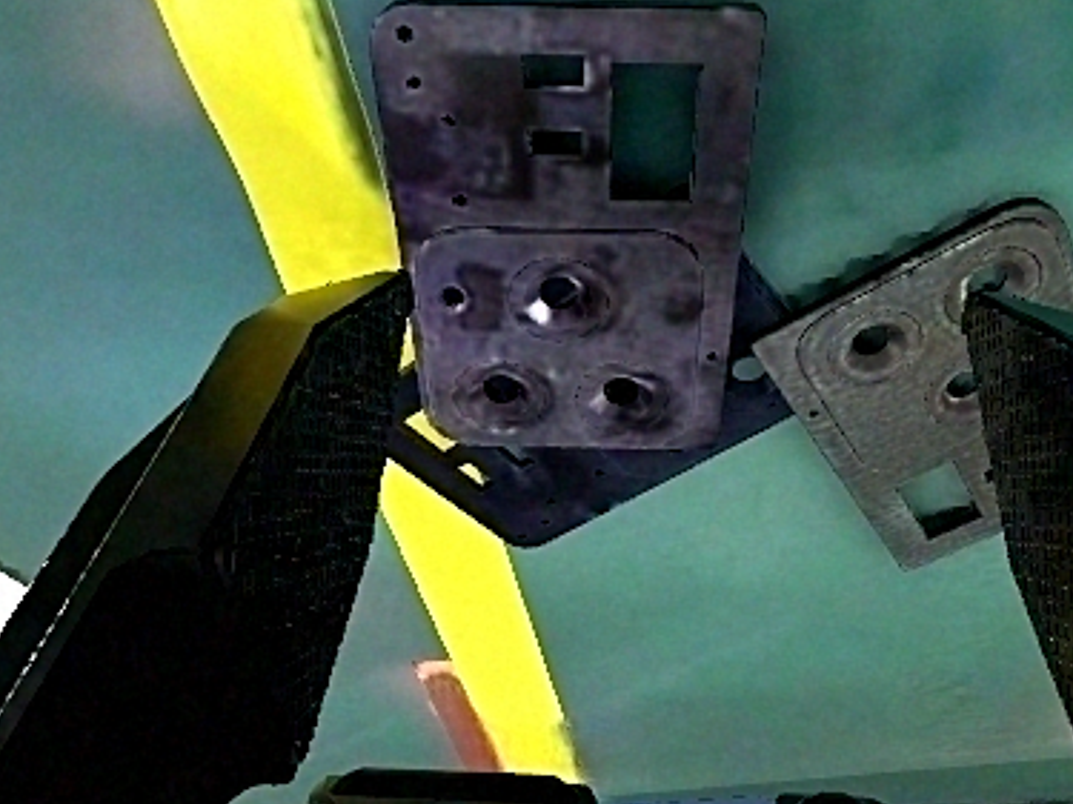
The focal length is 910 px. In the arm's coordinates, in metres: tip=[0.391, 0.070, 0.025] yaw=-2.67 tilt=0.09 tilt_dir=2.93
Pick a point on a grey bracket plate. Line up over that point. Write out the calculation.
Grey bracket plate: pixel (899, 396)
Going straight down, the gripper lands at: (656, 164)
Offset right in the image ≈ 0.043 m
Offset up in the image ≈ -0.041 m
Image right, in the arm's axes = (cos(yaw), sin(yaw)) = (cos(-2.67), sin(-2.67)) = (-0.891, -0.454)
Image up, in the arm's axes = (-sin(yaw), cos(yaw)) = (0.454, -0.891)
Move = offset right × image right + offset up × image up = 0.043 × (-0.891, -0.454) + (-0.041) × (0.454, -0.891) = (-0.057, 0.017) m
Target = tip + move = (0.391, 0.070) + (-0.057, 0.017) = (0.334, 0.087) m
Length of the move = √((-0.057)² + 0.017²) = 0.059 m
Lined up to begin with (within 0.02 m)? 0.059 ≥ 0.02, so no
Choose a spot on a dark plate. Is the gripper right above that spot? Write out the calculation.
Dark plate: pixel (633, 327)
Going straight down, the gripper lands at: (656, 164)
Offset right in the image ≈ -0.003 m
Offset up in the image ≈ -0.024 m
Image right, in the arm's axes = (cos(yaw), sin(yaw)) = (cos(-2.67), sin(-2.67)) = (-0.891, -0.454)
Image up, in the arm's axes = (-sin(yaw), cos(yaw)) = (0.454, -0.891)
Move = offset right × image right + offset up × image up = -0.003 × (-0.891, -0.454) + (-0.024) × (0.454, -0.891) = (-0.008, 0.023) m
Target = tip + move = (0.391, 0.070) + (-0.008, 0.023) = (0.383, 0.093) m
Length of the move = √((-0.008)² + 0.023²) = 0.024 m
Lined up (within 0.02 m)? 0.024 ≥ 0.02, so no
